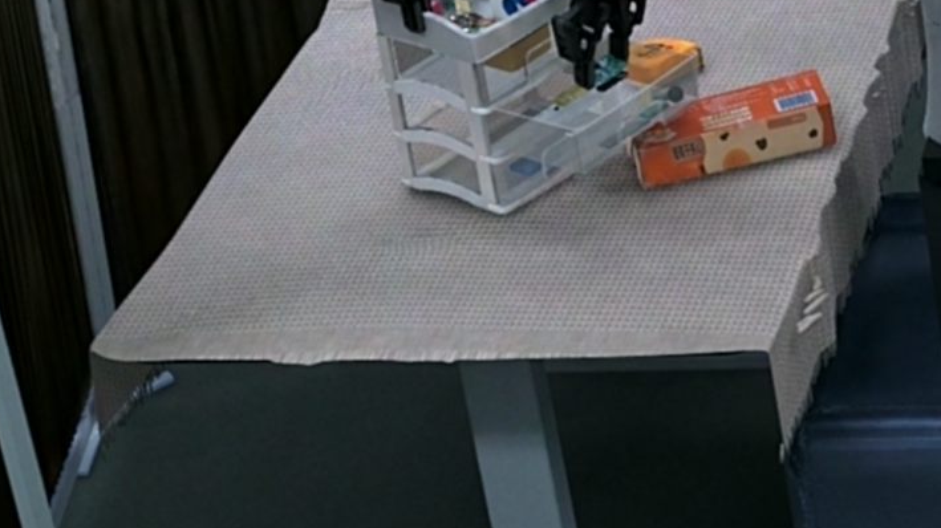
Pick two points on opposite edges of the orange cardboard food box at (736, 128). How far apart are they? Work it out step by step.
True size ≈ 22.2 cm
Edge pixels: (629, 155), (830, 105)
Size in the image = √((830 − 629)² + (155 − 105)²) = 207 px
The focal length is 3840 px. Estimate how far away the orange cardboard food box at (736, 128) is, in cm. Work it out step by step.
Distance = focal length × true size ÷ size in the image = 3840 × 22.2 ÷ 207 = 411.8 cm
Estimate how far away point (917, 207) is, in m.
4.690
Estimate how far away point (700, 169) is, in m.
4.115
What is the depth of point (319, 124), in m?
4.399
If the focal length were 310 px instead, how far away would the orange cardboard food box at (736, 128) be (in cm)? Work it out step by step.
Distance = focal length × true size ÷ size in the image = 310 × 22.2 ÷ 207 = 33.2 cm
